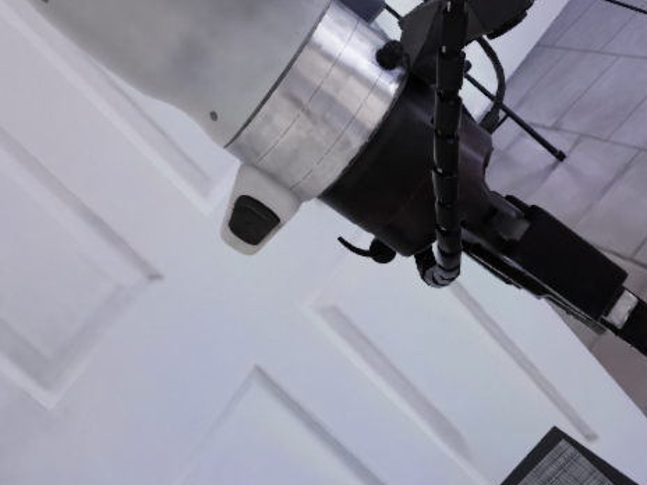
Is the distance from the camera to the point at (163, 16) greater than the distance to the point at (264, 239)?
No.
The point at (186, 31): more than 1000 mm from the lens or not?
No.
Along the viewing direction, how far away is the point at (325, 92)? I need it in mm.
524 mm.
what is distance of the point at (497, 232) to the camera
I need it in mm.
543 mm.
